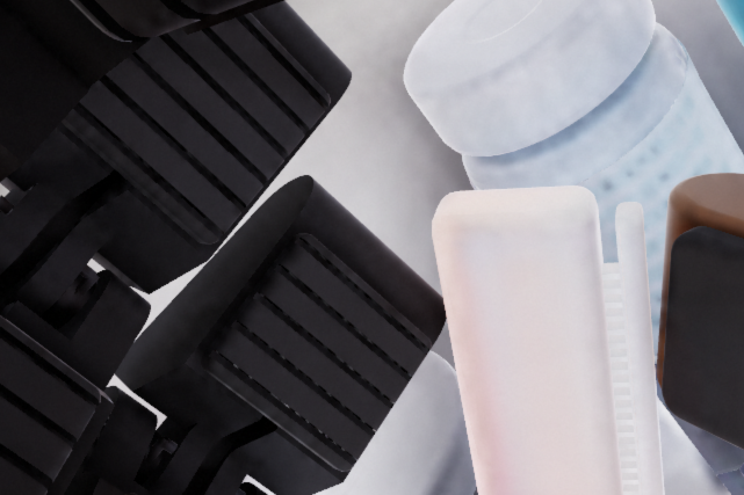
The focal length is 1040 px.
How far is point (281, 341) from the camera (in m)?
0.108
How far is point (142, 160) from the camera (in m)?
0.095
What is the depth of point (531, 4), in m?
0.208
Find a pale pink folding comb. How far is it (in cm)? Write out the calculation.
Location: (517, 355)
Endpoints: (452, 351), (652, 336)
Span in the image = √((652 - 452)² + (351 - 336)²) = 201 px
Real span ≈ 2.3 cm
Depth = focal length × real span / span in the image = 1040 × 2.3 / 201 = 11.9 cm
